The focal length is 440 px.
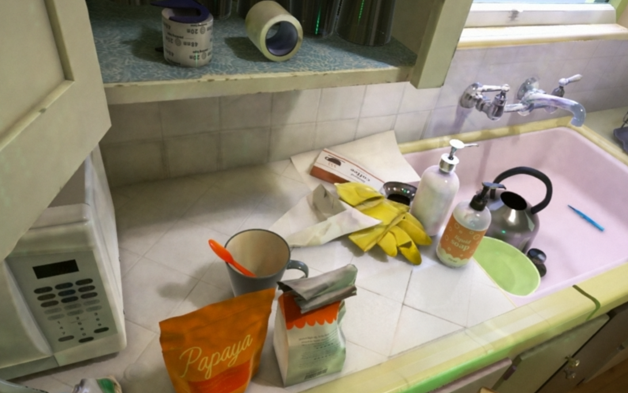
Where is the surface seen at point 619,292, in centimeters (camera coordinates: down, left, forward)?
(18.2, -58.1, 80.7)

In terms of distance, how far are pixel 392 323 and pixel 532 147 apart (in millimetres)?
925

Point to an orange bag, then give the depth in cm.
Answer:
[213,352], 52.0 cm

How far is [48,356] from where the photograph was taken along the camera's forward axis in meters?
0.53

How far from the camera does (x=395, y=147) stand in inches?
42.61

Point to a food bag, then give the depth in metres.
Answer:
[317,336], 0.552 metres

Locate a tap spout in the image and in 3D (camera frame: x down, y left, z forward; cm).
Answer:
(539,97), at (-24.1, -55.1, 104.8)

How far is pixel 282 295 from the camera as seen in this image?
553mm

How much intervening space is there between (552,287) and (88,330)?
804mm

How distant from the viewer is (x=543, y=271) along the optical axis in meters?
1.07

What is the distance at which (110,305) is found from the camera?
528mm

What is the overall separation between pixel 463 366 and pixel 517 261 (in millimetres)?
460

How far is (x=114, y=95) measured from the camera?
0.46 meters

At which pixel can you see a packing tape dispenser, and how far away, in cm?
[177, 23], 46.5 cm

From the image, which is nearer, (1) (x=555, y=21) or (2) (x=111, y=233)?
(2) (x=111, y=233)

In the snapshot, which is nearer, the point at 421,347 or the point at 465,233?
the point at 421,347

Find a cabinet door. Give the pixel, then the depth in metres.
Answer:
(523, 370), 0.930 metres

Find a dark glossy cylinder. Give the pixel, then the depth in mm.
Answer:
(361,12), 599 mm

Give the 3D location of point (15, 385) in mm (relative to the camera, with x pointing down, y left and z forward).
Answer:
(182, 287, 428)

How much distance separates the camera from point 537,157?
1.39 meters

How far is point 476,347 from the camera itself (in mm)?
683

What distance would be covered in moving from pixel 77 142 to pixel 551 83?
127.2 cm

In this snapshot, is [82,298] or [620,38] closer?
[82,298]
